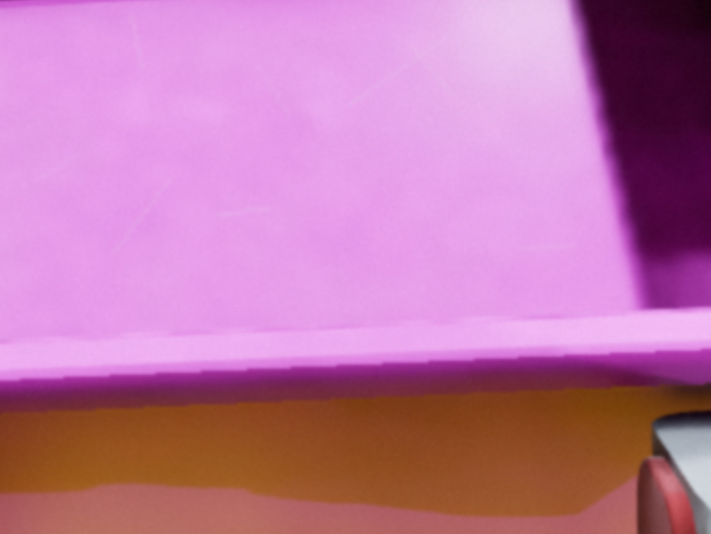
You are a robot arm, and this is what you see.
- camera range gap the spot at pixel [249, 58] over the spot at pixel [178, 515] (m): 0.142
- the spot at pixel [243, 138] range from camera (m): 0.340
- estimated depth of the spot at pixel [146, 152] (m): 0.337
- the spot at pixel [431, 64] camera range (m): 0.354
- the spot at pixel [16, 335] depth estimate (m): 0.307
